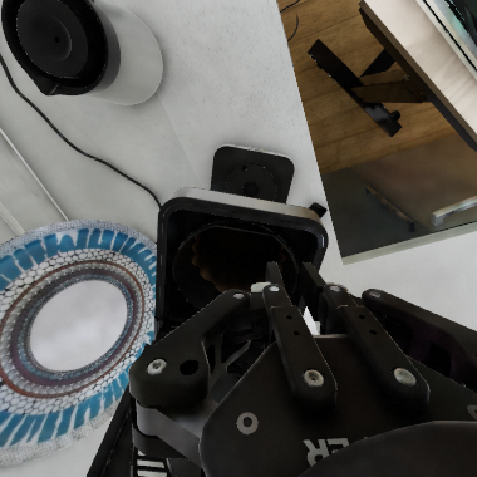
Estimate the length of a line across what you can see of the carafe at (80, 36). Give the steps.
Actual size: about 18.3 cm
Edges: (16, 59), (136, 17)
Size in the image = sqrt((136 - 16)^2 + (59 - 17)^2) = 127 px
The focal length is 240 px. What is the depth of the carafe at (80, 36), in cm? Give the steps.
Distance from the camera = focal length * actual size / size in the image = 240 * 18.3 / 127 = 34.6 cm
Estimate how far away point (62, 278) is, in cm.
47.8
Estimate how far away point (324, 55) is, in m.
1.144
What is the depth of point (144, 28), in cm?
41.4
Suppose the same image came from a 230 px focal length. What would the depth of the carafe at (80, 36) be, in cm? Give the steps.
Distance from the camera = focal length * actual size / size in the image = 230 * 18.3 / 127 = 33.1 cm
